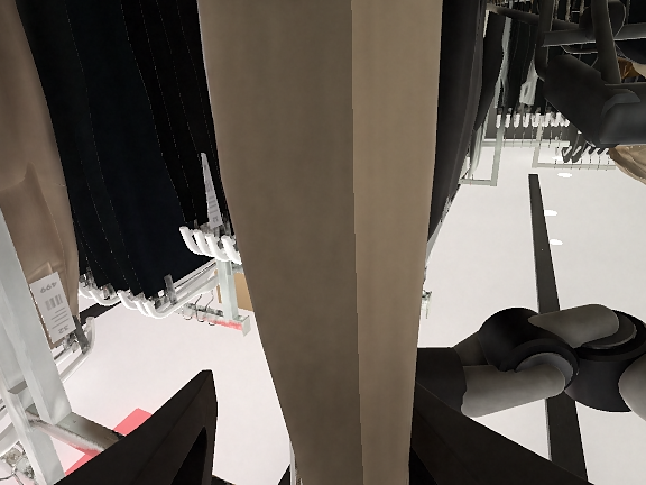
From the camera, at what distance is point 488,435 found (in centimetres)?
6.9

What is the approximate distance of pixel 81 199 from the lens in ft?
2.137

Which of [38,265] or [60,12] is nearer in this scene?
[38,265]

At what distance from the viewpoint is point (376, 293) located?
38mm

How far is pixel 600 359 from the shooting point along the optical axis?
1.029ft

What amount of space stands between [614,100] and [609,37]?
0.061 meters

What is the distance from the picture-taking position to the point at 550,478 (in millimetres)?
57

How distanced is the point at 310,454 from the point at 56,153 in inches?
25.19

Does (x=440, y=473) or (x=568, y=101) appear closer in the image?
(x=440, y=473)

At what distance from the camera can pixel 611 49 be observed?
252mm

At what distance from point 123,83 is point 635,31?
1.928 ft

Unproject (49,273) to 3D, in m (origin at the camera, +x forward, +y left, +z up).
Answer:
(0.521, 0.384, -0.043)

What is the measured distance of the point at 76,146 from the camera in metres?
0.608

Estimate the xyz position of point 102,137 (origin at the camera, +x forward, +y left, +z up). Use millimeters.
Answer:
(558, 327, 156)

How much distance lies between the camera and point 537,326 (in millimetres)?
328

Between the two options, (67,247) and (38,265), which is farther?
(67,247)

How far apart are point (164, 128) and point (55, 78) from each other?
0.185 metres

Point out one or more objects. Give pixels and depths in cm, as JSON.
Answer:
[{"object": "cart", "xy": [584, 92], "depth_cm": 24.9}]
